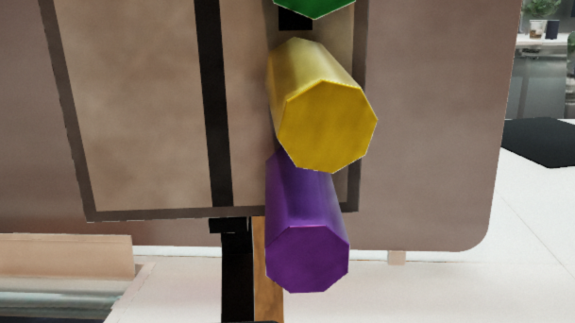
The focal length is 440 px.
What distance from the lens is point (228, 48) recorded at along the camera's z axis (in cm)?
7.2

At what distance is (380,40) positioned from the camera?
0.450 metres

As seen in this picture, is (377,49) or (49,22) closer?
(49,22)

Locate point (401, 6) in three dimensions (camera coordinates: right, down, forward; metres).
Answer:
(0.114, -0.154, 0.437)

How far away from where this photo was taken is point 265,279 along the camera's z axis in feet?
0.677

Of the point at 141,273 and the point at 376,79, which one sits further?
the point at 141,273

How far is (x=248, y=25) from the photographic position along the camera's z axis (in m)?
0.071

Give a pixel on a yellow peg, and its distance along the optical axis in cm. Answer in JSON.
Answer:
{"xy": [306, 122], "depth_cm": 5.0}

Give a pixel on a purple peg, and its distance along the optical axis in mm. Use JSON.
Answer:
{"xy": [295, 220], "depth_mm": 56}

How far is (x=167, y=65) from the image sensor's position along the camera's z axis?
7.3cm

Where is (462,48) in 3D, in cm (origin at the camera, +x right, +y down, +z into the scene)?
(17.8, -11.5, 44.6)

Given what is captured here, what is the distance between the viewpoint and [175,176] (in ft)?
0.264

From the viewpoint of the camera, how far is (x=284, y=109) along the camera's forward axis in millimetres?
49

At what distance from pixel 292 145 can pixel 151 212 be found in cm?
4.3

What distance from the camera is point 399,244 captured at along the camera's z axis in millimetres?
529

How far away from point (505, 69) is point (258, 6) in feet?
1.470

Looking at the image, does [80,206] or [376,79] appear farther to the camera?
[80,206]

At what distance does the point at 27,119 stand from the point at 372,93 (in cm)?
39.5

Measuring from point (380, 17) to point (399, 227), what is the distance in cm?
24.0
